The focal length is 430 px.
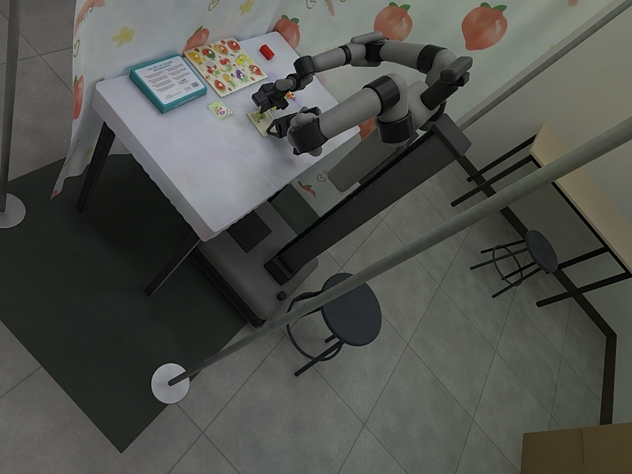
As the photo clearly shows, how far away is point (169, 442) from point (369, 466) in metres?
0.992

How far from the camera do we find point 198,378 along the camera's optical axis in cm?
179.5

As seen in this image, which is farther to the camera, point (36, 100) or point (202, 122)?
point (36, 100)

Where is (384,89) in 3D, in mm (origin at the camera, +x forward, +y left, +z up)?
(1117, -174, 375)

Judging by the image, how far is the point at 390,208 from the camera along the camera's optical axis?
308.8 centimetres

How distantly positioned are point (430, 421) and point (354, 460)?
0.590 meters

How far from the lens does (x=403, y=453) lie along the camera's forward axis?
2238 millimetres

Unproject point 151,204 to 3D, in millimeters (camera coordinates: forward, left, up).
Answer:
(2012, 778, 156)

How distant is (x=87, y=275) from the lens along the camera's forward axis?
1.706 meters

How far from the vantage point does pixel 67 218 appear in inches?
69.15

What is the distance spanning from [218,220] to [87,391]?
2.789 feet

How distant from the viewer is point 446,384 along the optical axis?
8.674ft

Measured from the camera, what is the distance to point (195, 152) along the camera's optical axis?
1.354 m

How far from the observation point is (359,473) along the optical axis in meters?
2.045

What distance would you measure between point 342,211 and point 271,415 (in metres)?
0.979

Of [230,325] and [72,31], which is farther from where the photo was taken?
[72,31]

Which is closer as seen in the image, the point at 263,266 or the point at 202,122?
the point at 202,122

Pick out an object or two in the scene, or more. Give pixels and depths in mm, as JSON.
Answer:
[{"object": "beige fruit puzzle board", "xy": [246, 70], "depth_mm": 1661}, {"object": "stool", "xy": [357, 321], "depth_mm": 1819}]
